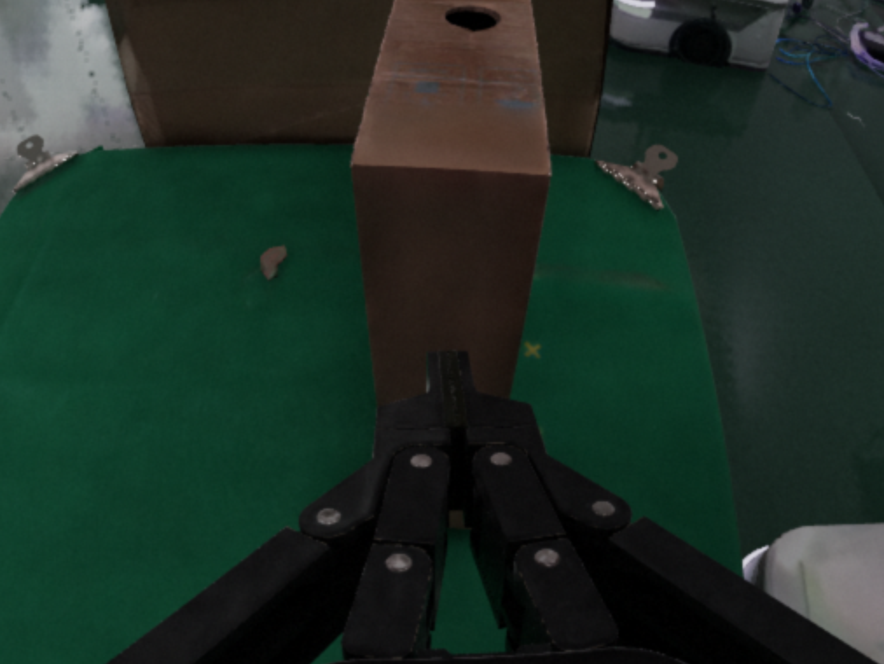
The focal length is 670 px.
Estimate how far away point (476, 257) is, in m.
0.188
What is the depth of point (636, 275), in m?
0.468
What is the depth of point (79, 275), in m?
0.481
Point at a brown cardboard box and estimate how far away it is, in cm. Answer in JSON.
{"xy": [465, 44], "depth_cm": 20.2}
